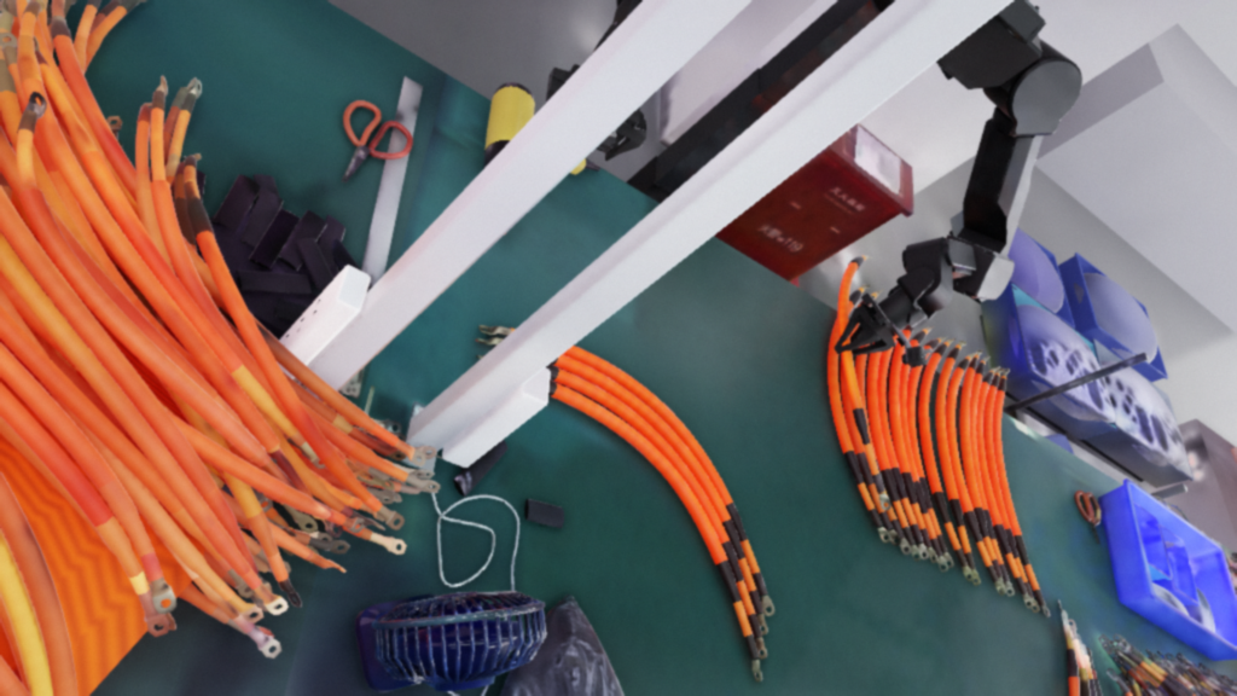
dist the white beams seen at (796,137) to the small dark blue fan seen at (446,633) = 0.53 m
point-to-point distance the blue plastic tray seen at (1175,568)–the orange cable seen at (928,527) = 0.97 m
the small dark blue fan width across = 0.09 m
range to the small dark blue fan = 0.85 m
